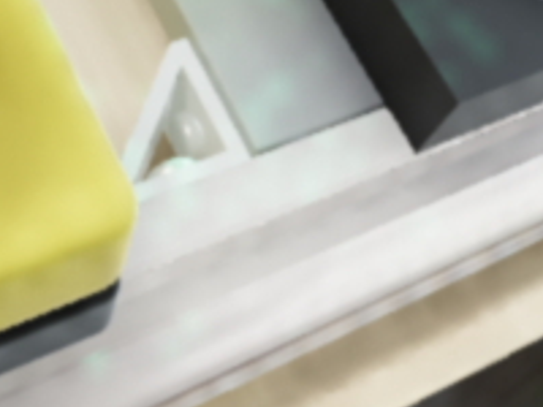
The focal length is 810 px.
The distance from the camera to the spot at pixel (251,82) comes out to 17 cm.
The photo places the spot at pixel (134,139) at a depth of 16 cm.
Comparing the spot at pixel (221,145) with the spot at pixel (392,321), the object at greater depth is the spot at pixel (392,321).
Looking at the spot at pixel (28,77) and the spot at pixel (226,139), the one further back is the spot at pixel (226,139).
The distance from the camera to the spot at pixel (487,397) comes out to 113 cm.
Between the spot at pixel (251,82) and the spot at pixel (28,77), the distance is 8 cm.
